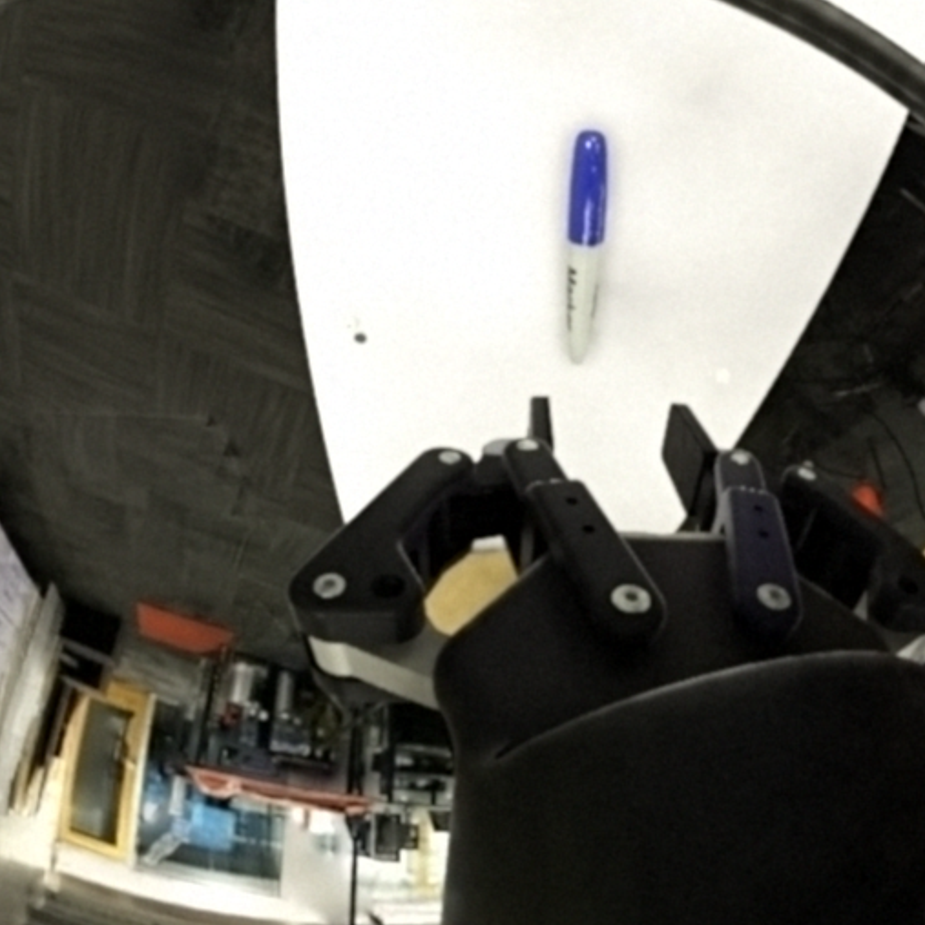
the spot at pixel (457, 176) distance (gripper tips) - 14 cm
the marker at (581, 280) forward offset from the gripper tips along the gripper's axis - 9 cm
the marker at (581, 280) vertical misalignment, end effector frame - 3 cm up
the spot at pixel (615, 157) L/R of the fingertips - right
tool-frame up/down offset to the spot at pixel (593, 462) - 11 cm down
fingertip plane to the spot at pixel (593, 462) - 17 cm
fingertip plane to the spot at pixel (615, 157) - 9 cm
